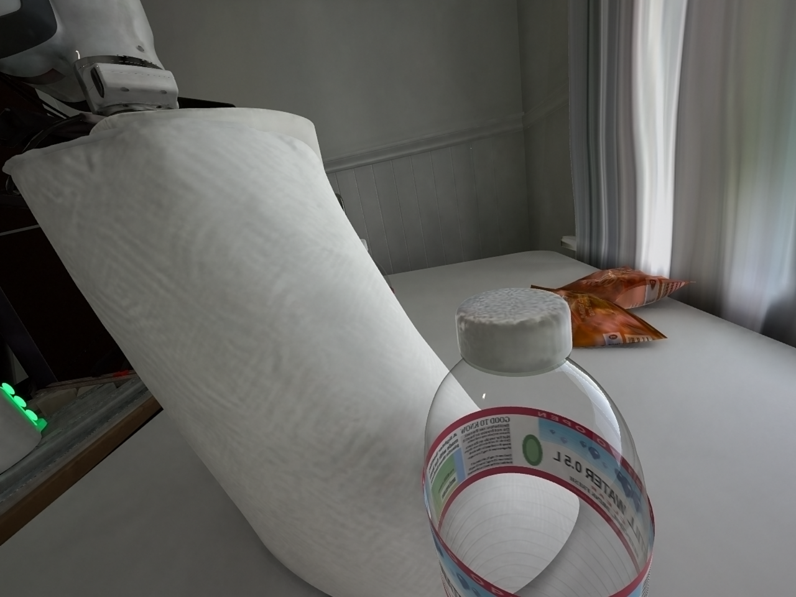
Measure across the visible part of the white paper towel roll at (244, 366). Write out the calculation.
Real size: about 13.6 cm
Edge pixels: (168, 416), (383, 277)
Apparent size = sqrt((383 - 168)^2 + (416 - 277)^2) = 256 px
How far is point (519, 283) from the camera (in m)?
0.676
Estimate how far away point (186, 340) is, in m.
0.139
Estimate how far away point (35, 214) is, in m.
0.147
